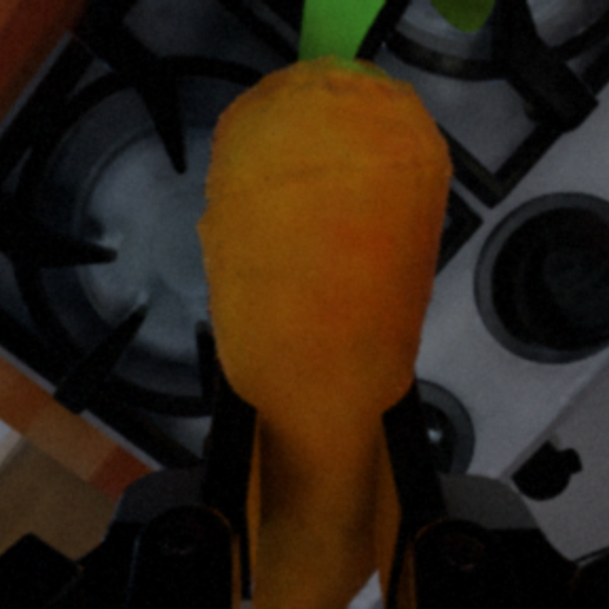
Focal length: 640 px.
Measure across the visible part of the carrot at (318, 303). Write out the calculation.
Physical span ≈ 3.5 cm
Edge pixels: (207, 282), (422, 324)
Span in the image = √((422 - 207)² + (324 - 282)²) = 219 px
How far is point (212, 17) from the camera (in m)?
0.203
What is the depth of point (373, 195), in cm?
9.1
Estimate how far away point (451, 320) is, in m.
0.225
